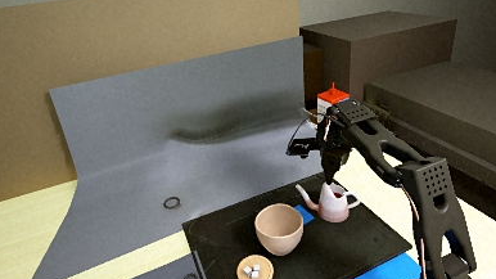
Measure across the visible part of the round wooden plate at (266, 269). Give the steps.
Physical size ≈ 6.1 cm
Opposite edges: (238, 269), (273, 269)
Apparent size = 273 − 238 = 35 px
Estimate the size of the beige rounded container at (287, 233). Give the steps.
Physical size ≈ 8.7 cm
Opposite edges: (262, 245), (296, 211)
Apparent size = √((296 − 262)² + (245 − 211)²) = 48 px
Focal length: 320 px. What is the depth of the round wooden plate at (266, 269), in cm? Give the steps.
Distance from the camera = focal length × physical size / apparent size = 320 × 6.1 / 35 = 55.8 cm
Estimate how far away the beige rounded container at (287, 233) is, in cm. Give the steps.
Distance from the camera = focal length × physical size / apparent size = 320 × 8.7 / 48 = 58.0 cm
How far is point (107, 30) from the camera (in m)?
0.767
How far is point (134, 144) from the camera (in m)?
0.853
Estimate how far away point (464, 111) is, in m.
0.750
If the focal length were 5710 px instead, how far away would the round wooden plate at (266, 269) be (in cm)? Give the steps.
Distance from the camera = focal length × physical size / apparent size = 5710 × 6.1 / 35 = 995.2 cm
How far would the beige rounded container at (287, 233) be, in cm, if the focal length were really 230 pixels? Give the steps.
Distance from the camera = focal length × physical size / apparent size = 230 × 8.7 / 48 = 41.7 cm
